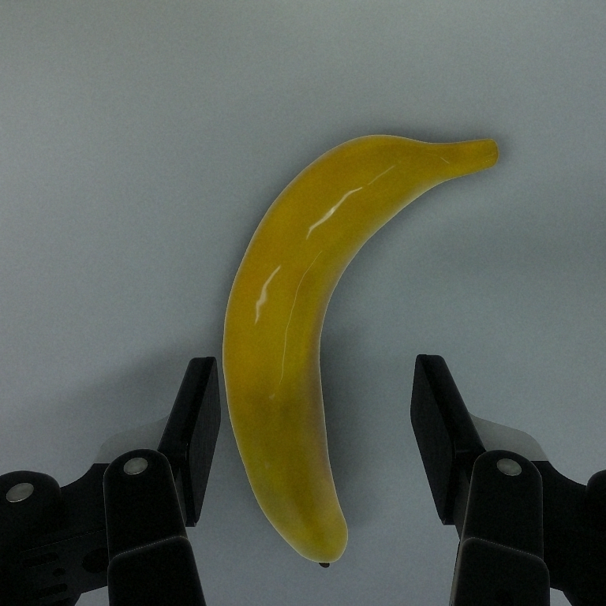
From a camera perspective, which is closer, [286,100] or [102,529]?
[102,529]

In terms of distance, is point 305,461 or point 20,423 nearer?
point 305,461

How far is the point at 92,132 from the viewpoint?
19.1 centimetres

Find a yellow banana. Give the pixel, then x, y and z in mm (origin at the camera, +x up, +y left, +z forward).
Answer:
[279, 432], at (-49, 9, 197)

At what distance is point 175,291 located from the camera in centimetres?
21.4

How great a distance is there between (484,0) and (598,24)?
0.131 ft

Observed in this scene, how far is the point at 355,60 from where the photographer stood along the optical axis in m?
0.18

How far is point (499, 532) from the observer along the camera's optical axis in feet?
0.27

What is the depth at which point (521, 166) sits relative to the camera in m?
0.19

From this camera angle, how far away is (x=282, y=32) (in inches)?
7.00

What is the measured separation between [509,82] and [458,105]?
0.02 meters

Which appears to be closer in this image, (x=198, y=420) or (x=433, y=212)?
(x=198, y=420)

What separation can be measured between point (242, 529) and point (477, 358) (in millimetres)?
144

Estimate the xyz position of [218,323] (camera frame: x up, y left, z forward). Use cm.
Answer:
(-0.9, 3.6, 21.9)

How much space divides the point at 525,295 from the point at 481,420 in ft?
0.38

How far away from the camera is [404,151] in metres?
0.17

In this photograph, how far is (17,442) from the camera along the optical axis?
244 millimetres

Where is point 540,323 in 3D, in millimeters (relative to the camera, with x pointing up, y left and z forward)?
(-8, -99, 217)
